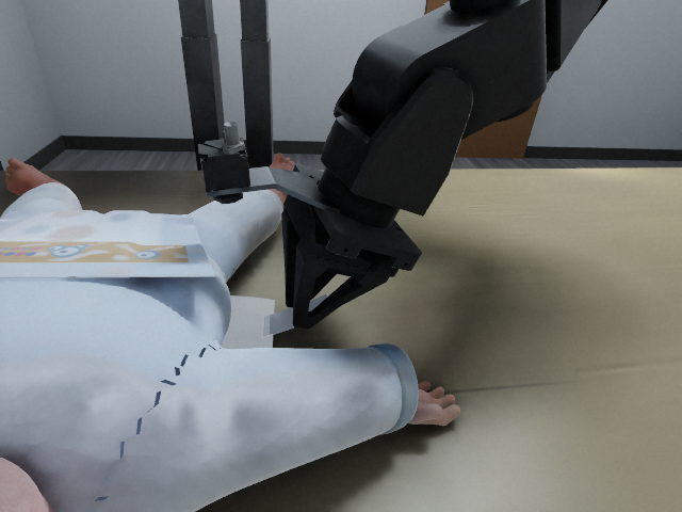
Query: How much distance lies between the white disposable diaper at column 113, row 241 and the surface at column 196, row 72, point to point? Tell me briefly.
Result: Around 0.558 m, point to point.
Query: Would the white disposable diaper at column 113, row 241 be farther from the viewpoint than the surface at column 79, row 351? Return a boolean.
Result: True
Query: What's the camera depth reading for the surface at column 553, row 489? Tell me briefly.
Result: About 0.242 m from the camera.
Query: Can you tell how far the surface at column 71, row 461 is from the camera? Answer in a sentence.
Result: Its depth is about 0.156 m.
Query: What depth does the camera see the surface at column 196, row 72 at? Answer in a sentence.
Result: The depth is 0.714 m.
